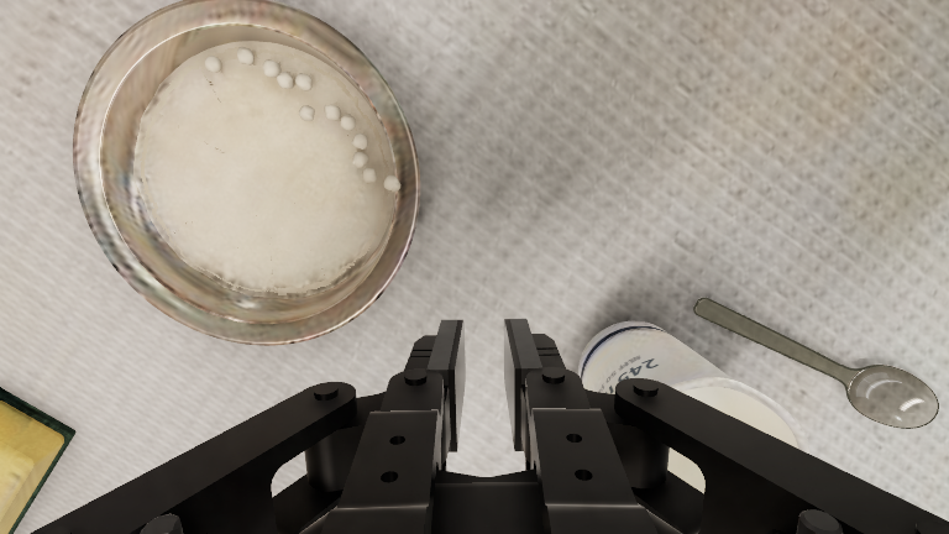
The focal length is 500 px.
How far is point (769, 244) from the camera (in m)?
0.242
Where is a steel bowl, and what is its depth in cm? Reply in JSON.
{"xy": [169, 46], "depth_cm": 19.0}
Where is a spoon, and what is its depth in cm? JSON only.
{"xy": [901, 394], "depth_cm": 25.8}
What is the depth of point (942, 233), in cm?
23.9
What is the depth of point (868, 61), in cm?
22.1
